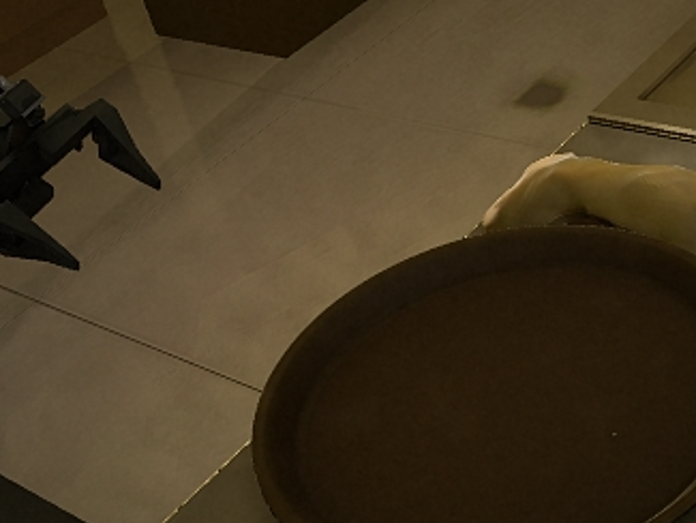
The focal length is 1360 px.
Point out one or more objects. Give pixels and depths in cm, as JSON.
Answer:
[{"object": "brown round tray", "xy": [510, 461], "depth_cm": 87.1}]

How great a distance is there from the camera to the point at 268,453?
91.4cm

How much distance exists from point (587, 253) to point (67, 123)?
466 mm

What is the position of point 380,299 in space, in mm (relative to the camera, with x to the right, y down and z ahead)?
(25, 28, 1032)

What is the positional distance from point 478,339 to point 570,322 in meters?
0.067

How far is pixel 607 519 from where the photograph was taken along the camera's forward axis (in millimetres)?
810

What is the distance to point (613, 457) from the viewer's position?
0.849m

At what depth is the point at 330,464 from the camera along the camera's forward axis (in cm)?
91.6

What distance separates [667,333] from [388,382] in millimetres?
198

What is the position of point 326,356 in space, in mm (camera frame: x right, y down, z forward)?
(-15, 69, 1002)

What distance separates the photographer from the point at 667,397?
0.878 m

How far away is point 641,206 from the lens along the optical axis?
1008mm

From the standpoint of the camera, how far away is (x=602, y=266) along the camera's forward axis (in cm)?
100.4

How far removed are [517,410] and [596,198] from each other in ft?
0.687

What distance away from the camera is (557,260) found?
1023 mm
